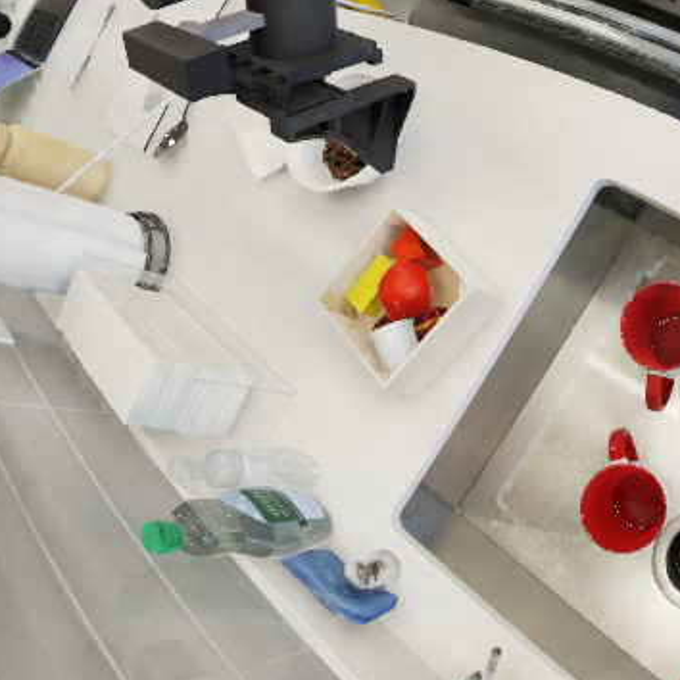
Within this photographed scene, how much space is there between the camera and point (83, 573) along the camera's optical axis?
51.9 centimetres

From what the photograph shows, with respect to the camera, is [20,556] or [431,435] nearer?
[20,556]

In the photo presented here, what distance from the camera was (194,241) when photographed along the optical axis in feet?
3.073

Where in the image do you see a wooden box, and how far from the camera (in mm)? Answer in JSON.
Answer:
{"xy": [450, 339], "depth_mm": 627}

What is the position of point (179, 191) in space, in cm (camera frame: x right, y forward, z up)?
(-24.5, 98.2, 22.8)

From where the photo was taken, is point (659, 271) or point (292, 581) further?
point (659, 271)

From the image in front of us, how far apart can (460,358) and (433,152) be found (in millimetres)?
234

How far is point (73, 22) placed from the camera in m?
1.405

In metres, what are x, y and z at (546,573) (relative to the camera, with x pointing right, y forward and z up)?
(0.240, 0.717, -0.271)

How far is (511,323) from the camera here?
2.064 ft

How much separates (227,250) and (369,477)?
37.8 cm

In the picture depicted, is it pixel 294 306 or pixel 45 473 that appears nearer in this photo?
pixel 45 473

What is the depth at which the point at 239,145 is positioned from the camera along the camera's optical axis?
3.001 feet

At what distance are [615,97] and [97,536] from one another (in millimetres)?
652

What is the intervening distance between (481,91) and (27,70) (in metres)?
1.273

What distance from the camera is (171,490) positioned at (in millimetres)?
719

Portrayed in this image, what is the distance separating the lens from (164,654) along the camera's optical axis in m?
0.480

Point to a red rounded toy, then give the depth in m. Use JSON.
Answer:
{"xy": [412, 287], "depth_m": 0.633}

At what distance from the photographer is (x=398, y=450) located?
2.220ft
